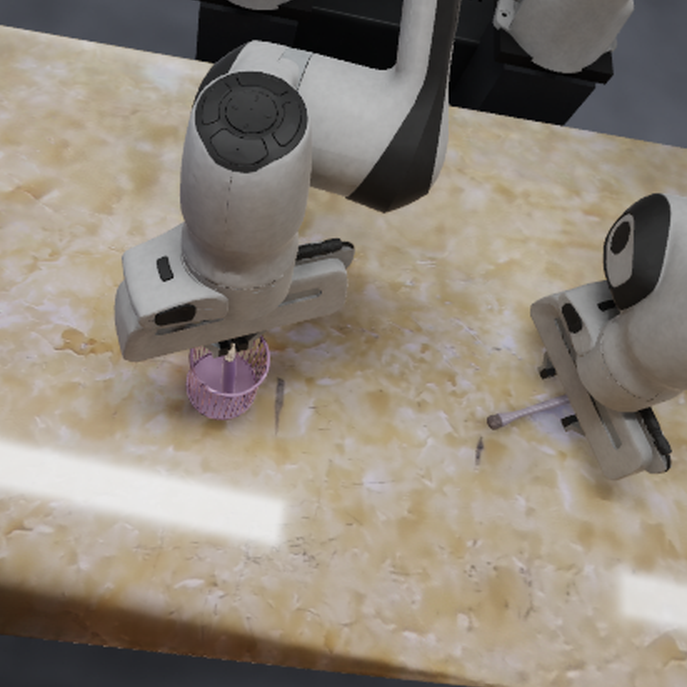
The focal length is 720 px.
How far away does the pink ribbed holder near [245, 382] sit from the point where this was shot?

Seen from the camera, the pink ribbed holder near [245, 382] lies at a depth of 79.3 cm.

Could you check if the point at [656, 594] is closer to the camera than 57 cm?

nope

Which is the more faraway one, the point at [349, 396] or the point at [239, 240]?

Of the point at [349, 396] and the point at [239, 240], the camera is farther from the point at [349, 396].

